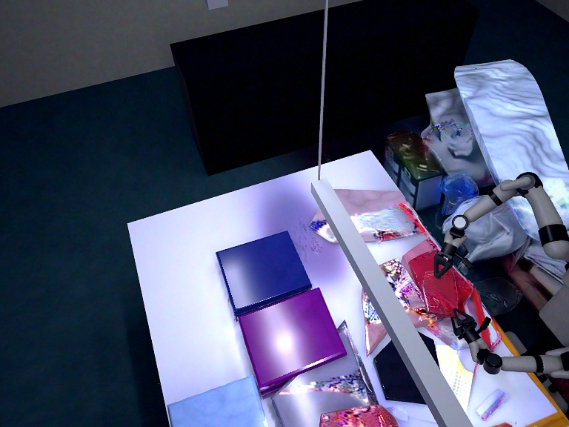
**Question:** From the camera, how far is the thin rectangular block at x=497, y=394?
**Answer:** 1.80 meters

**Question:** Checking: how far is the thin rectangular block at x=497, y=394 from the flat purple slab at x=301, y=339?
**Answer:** 0.80 meters

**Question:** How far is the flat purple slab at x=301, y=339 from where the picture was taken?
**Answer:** 1.83 meters

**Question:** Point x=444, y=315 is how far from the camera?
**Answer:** 1.92 meters

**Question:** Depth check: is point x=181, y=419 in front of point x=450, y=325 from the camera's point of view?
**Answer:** yep

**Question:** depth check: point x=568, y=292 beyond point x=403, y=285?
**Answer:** nope

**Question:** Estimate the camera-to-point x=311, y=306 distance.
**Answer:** 1.92 meters

